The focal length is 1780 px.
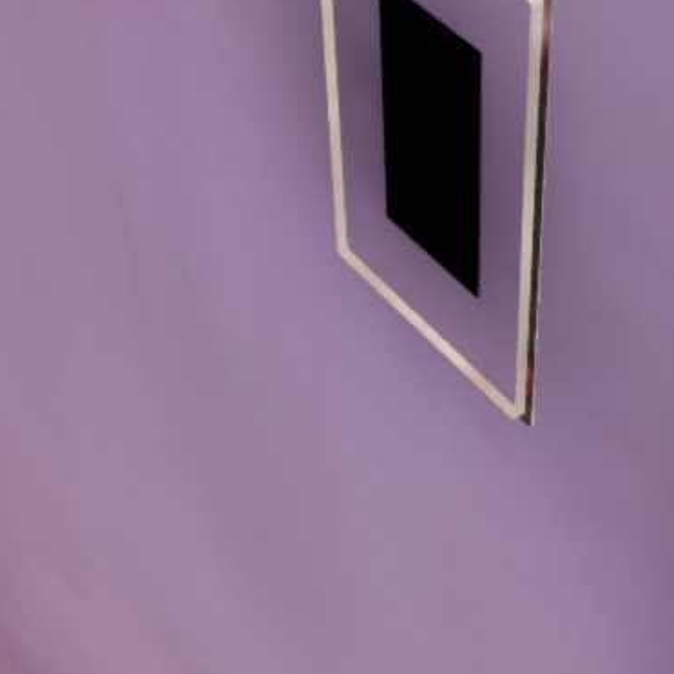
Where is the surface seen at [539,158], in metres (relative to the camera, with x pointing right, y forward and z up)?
(0.042, 0.370, 0.037)

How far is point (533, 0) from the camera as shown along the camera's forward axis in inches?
13.48

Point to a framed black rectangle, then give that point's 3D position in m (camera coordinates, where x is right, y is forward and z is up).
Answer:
(433, 173), at (0.022, 0.412, 0.038)

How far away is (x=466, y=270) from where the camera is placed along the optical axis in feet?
1.38

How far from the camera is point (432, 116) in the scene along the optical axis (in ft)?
1.32

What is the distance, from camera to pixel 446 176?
0.41 meters

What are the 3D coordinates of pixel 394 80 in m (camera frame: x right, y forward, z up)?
(0.013, 0.409, 0.059)

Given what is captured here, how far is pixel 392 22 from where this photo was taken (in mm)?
398

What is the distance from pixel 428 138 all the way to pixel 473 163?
0.02 meters

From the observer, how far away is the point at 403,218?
0.44m

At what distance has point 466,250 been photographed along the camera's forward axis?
1.363 feet

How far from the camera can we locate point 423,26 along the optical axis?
1.269 feet
